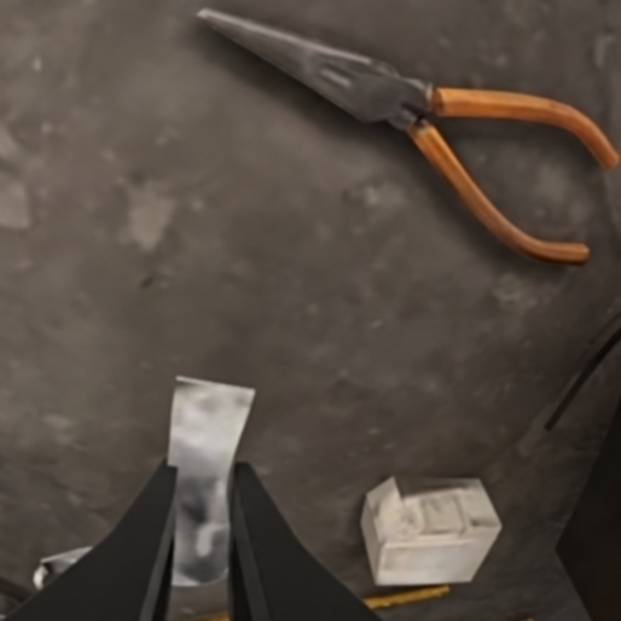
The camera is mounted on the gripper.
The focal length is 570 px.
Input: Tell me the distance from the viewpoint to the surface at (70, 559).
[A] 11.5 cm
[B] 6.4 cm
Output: A
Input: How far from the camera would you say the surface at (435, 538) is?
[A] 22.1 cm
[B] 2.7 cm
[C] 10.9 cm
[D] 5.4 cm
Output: A
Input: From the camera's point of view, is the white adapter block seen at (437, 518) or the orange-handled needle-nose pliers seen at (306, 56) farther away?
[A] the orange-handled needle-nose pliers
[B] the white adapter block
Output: B
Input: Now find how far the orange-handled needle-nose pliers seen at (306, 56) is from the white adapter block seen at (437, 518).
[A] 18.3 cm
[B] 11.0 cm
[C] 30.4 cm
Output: A
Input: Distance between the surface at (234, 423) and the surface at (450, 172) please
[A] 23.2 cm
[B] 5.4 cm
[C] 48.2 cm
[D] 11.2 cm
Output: D
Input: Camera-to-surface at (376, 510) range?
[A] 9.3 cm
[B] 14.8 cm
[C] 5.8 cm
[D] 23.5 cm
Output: D
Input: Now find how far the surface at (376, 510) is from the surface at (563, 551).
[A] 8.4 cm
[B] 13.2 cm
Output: A
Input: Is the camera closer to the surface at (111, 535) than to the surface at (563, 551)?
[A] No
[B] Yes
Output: B
